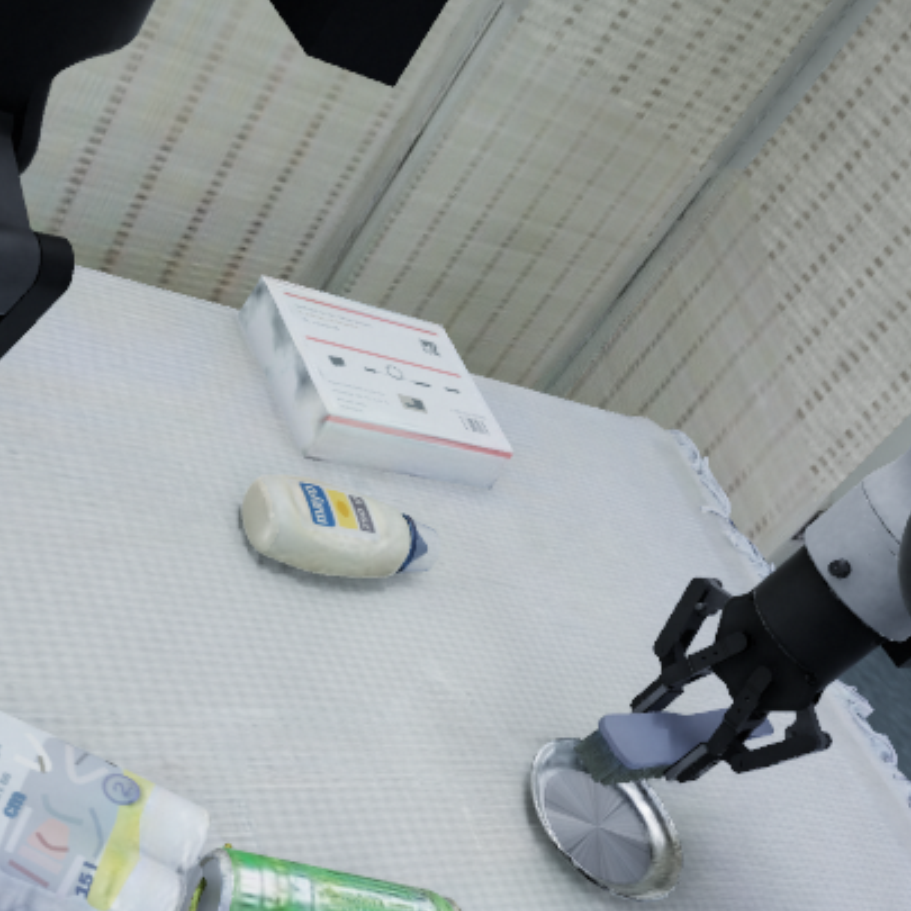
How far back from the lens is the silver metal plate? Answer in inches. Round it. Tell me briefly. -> I'd estimate 37 inches.
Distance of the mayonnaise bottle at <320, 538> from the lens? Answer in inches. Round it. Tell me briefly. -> Roughly 36 inches from the viewpoint.
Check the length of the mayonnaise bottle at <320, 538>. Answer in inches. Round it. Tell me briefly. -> Somewhere around 5 inches.
